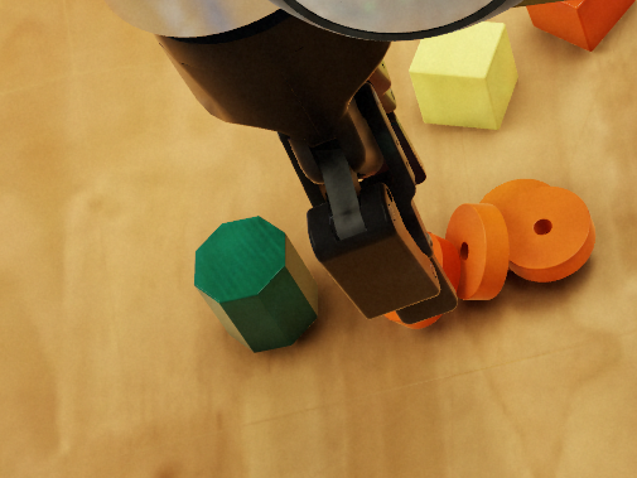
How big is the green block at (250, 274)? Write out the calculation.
Physical size ≈ 5.4 cm
Endpoints: (217, 228), (297, 340)
Size in the image = sqrt((297 - 217)^2 + (340 - 228)^2) = 138 px
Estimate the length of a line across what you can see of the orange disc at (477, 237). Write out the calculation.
Physical size ≈ 3.6 cm
Endpoints: (477, 203), (477, 299)
Size in the image = 299 - 203 = 96 px
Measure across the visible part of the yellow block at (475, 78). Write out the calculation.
Physical size ≈ 4.2 cm
Endpoints: (416, 94), (515, 69)
Size in the image = sqrt((515 - 416)^2 + (94 - 69)^2) = 102 px
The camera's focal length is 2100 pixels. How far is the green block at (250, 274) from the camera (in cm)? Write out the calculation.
Depth = focal length * physical size / size in the image = 2100 * 5.4 / 138 = 82.2 cm
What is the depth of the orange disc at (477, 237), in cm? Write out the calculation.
Depth = focal length * physical size / size in the image = 2100 * 3.6 / 96 = 78.8 cm
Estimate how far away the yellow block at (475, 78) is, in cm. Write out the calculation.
Depth = focal length * physical size / size in the image = 2100 * 4.2 / 102 = 86.5 cm
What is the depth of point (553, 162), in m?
0.833
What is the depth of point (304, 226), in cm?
85.2
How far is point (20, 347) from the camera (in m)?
0.859
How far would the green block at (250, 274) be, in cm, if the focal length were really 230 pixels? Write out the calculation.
Depth = focal length * physical size / size in the image = 230 * 5.4 / 138 = 9.0 cm
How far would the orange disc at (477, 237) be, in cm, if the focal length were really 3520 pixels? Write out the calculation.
Depth = focal length * physical size / size in the image = 3520 * 3.6 / 96 = 132.0 cm
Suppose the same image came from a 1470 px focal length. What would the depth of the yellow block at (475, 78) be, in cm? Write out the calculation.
Depth = focal length * physical size / size in the image = 1470 * 4.2 / 102 = 60.5 cm
